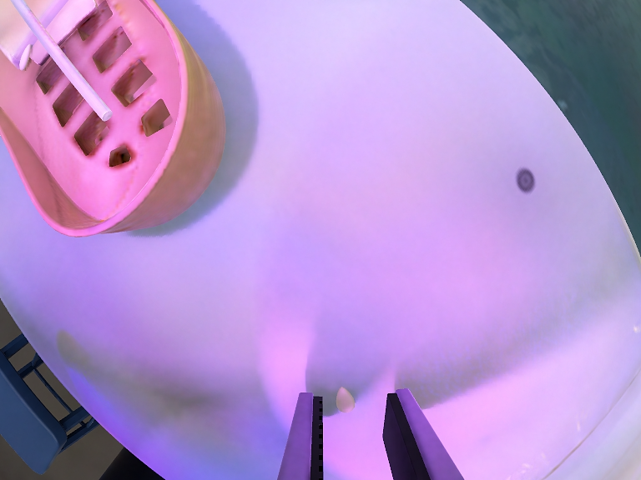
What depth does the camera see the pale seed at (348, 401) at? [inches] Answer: 4.1 in
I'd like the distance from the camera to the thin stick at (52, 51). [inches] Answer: 2.7 in
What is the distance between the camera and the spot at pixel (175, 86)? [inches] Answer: 3.1 in
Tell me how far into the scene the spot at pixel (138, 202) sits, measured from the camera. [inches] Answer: 2.5 in
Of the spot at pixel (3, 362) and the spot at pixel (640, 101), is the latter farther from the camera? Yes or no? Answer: No
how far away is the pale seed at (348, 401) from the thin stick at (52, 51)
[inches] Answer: 6.4 in
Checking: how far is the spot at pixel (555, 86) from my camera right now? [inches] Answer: 5.6 in
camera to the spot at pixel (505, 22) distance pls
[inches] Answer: 5.4 in
